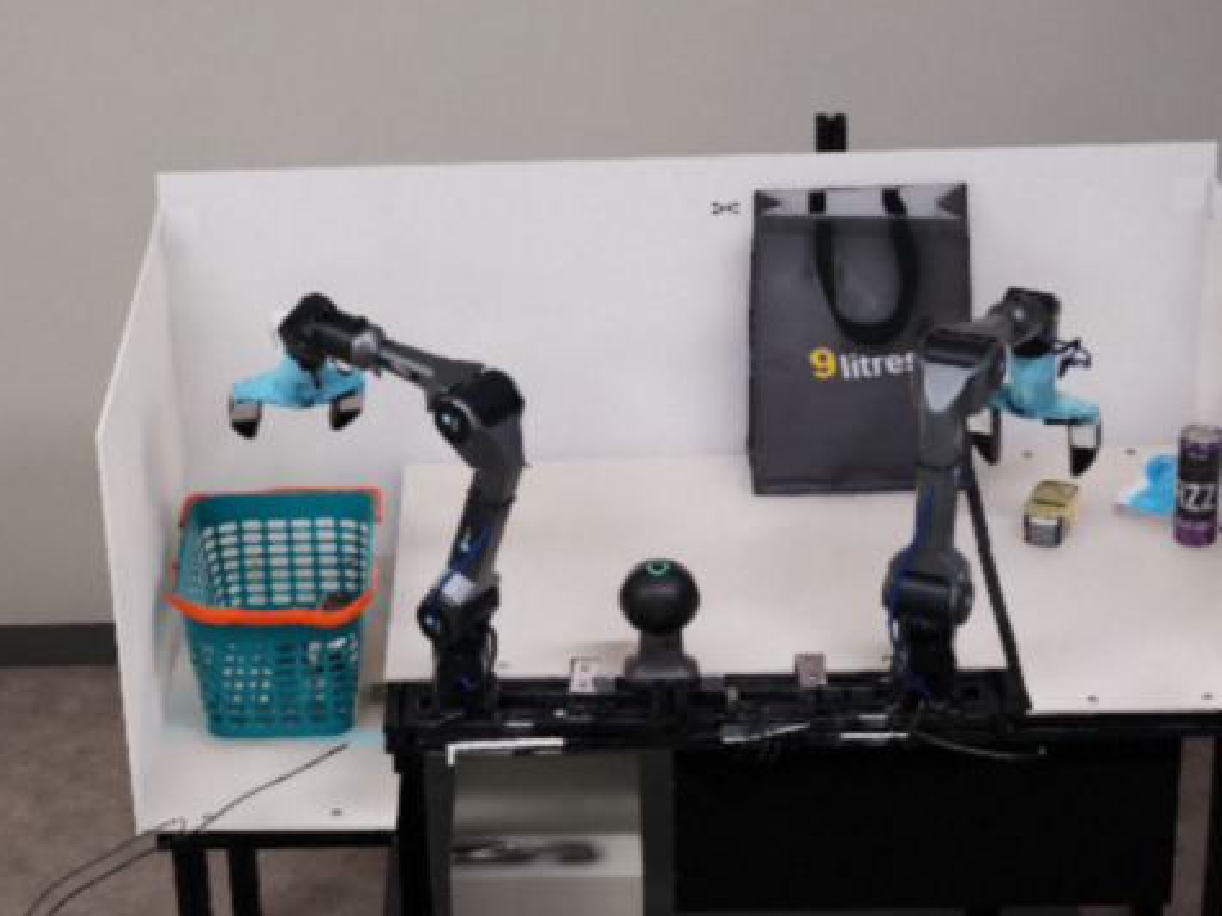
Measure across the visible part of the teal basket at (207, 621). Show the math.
Physical size ~ 23.9 cm
Edge pixels: (177, 612), (365, 612)
Size in the image = 365 - 177 = 188 px
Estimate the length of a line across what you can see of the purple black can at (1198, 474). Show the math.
Physical size ~ 16.3 cm
Edge pixels: (1194, 547), (1202, 424)
Size in the image = sqrt((1202 - 1194)**2 + (547 - 424)**2) = 123 px
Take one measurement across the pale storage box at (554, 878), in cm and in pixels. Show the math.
Physical size ~ 23.9 cm
Edge pixels: (450, 881), (642, 877)
Size in the image = sqrt((642 - 450)**2 + (881 - 877)**2) = 192 px
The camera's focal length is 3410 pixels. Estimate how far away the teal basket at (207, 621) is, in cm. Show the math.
Depth = focal length * physical size / size in the image = 3410 * 23.9 / 188 = 433.5 cm
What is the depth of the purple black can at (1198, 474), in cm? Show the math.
Depth = focal length * physical size / size in the image = 3410 * 16.3 / 123 = 451.9 cm
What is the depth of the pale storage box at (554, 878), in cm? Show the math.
Depth = focal length * physical size / size in the image = 3410 * 23.9 / 192 = 424.5 cm
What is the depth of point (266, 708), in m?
4.500
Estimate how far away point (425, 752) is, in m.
4.193
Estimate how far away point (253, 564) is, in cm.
485.4
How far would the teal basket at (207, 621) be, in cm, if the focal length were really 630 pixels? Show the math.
Depth = focal length * physical size / size in the image = 630 * 23.9 / 188 = 80.1 cm
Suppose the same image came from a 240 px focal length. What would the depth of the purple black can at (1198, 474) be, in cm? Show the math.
Depth = focal length * physical size / size in the image = 240 * 16.3 / 123 = 31.8 cm
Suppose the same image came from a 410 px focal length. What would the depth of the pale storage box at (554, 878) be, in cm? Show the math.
Depth = focal length * physical size / size in the image = 410 * 23.9 / 192 = 51.0 cm
